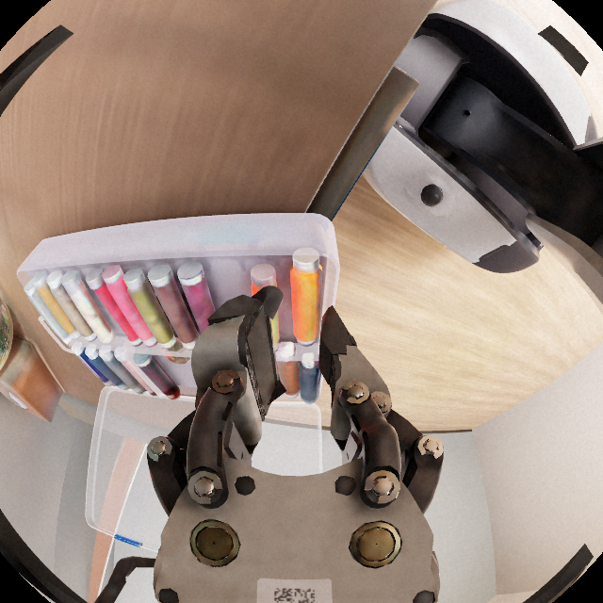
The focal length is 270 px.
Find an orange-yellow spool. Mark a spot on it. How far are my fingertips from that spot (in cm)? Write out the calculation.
Where the fingertips would meet: pixel (300, 320), depth ≈ 13.4 cm
Orange-yellow spool: pixel (306, 297), depth ≈ 12.8 cm
Ahead = object depth - fingertip depth = 12.8 - 13.4 = -0.6 cm
Right of the fingertips ≈ 0.3 cm
Down from the fingertips ≈ -1.1 cm
Total distance = √(ahead² + right² + down²) = √((-0.6)² + 0.3² + (-1.1)²) = 1.3 cm
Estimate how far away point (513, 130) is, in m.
0.376
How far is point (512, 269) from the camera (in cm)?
62.8
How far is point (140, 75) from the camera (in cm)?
8.1
